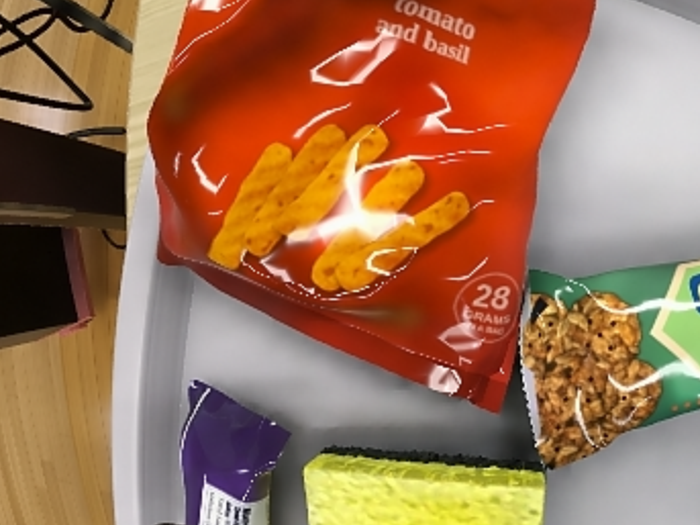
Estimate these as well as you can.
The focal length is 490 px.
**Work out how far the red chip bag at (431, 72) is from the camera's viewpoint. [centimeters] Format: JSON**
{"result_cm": 10}

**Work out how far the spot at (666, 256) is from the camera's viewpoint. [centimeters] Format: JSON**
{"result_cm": 13}

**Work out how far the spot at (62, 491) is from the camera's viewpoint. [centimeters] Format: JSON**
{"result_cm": 110}

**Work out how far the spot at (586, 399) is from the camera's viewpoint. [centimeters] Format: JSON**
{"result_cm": 12}

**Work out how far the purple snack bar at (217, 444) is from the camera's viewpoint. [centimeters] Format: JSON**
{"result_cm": 14}

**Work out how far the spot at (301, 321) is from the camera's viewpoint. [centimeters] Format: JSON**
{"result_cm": 13}

